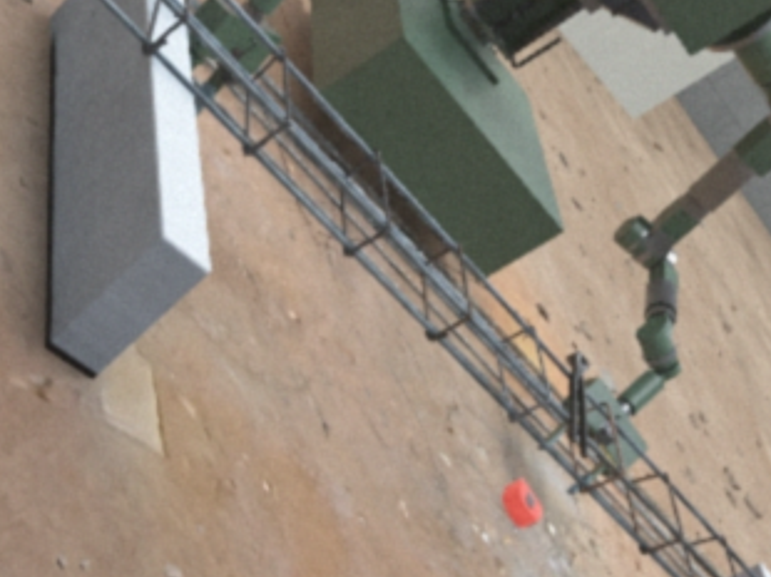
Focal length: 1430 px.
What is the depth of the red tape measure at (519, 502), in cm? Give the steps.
Real span ≈ 7.7 cm
Endpoints: (507, 485), (534, 524)
Apparent span = √((534 − 507)² + (524 − 485)²) = 47 px
Distance from the camera = focal length × real span ÷ apparent span = 1430 × 7.7 ÷ 47 = 234.3 cm
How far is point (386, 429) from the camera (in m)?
2.11
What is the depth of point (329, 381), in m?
2.03
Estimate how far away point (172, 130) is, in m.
1.52
